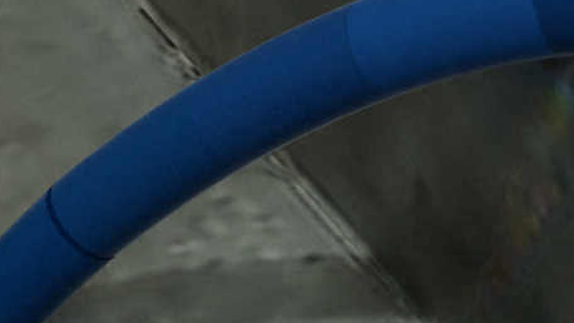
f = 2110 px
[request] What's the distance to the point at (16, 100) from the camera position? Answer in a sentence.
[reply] Seen from the camera, the point at (16, 100) lies at a depth of 49.6cm.
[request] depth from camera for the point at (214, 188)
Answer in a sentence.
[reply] From where the picture was taken, the point at (214, 188) is about 47.1cm away.
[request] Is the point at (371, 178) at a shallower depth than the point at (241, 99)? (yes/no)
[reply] No.
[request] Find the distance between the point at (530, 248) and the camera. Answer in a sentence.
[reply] In this image, the depth of the point at (530, 248) is roughly 39.9cm.
